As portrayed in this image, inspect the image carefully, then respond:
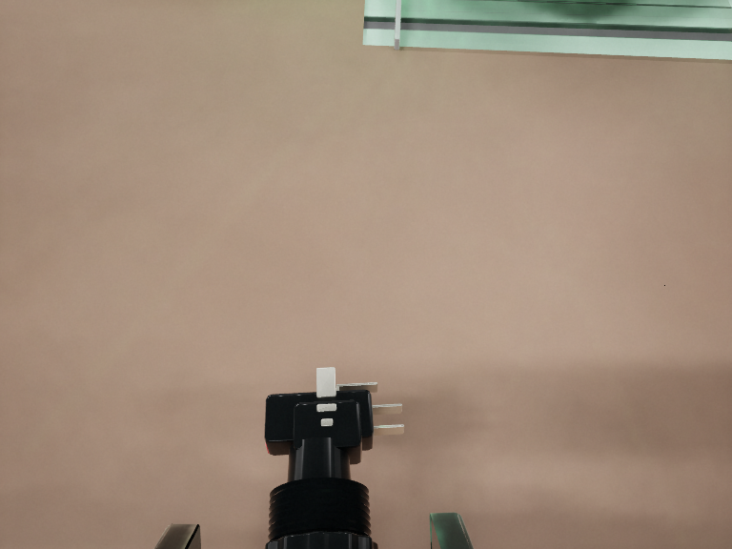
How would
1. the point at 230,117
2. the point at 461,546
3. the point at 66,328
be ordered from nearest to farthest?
the point at 461,546 < the point at 66,328 < the point at 230,117

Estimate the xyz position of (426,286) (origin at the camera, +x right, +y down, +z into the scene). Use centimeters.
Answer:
(2.3, 0.5, 24.5)

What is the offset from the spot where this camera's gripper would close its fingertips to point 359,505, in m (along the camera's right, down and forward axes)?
(0.009, -0.015, -0.007)

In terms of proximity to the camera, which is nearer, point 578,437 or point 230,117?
point 578,437

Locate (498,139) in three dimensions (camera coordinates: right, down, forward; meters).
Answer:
(0.058, -0.059, 0.279)

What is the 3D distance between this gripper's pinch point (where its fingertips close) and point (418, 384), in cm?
8.3

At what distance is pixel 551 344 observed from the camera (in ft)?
0.77

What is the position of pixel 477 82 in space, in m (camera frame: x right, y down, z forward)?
(0.052, -0.089, 0.296)

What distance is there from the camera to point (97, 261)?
0.827 ft

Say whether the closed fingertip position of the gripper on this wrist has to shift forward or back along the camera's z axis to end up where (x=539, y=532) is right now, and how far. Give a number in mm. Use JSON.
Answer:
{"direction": "forward", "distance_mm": 49}

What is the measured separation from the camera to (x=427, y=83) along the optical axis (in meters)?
0.30

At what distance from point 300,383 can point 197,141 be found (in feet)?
0.40

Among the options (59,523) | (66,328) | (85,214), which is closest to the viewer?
(59,523)

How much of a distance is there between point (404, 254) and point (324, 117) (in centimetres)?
7.9

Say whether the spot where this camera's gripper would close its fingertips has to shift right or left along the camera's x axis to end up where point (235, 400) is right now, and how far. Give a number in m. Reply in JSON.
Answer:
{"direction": "left", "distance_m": 0.036}

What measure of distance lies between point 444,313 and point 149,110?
0.540 feet

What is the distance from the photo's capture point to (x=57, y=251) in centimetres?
25.4

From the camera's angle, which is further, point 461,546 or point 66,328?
point 66,328

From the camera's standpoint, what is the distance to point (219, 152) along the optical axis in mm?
278

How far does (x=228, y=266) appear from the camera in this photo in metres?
0.25

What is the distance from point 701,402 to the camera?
22.2 centimetres

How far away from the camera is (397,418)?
22.1cm

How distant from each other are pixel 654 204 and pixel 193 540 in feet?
0.71

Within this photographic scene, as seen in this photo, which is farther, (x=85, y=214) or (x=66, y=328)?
(x=85, y=214)

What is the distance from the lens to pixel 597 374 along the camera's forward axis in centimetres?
22.8

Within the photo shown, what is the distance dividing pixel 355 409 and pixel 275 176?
13.8cm

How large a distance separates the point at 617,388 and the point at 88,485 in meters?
0.18
